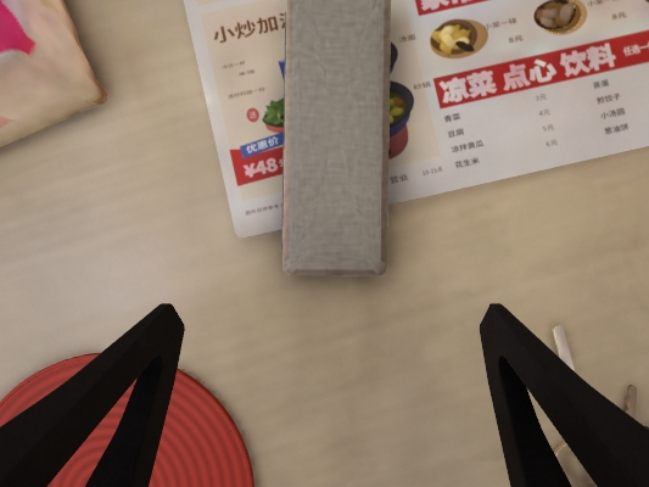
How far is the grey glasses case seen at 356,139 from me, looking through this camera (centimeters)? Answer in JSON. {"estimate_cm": 18.4}
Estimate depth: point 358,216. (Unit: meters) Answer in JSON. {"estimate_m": 0.183}
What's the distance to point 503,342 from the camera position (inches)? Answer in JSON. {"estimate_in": 3.6}
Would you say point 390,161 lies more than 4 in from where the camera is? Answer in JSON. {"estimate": true}
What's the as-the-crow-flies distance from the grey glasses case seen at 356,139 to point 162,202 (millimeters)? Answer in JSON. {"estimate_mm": 128}
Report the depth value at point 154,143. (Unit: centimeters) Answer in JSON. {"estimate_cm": 21.9}
